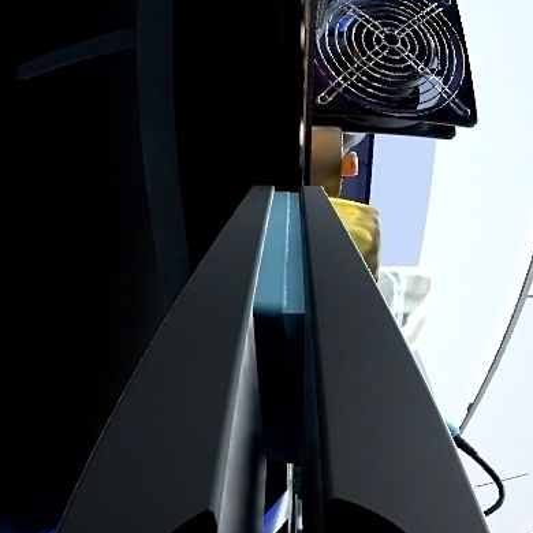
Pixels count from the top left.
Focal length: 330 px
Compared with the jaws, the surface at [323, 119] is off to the right.
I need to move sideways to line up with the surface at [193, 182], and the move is 2cm to the left.
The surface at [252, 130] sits 3cm from the gripper's fingertips.
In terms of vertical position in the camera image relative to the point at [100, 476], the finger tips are further up.
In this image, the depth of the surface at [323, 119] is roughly 31cm.
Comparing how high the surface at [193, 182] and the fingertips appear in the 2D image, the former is higher.
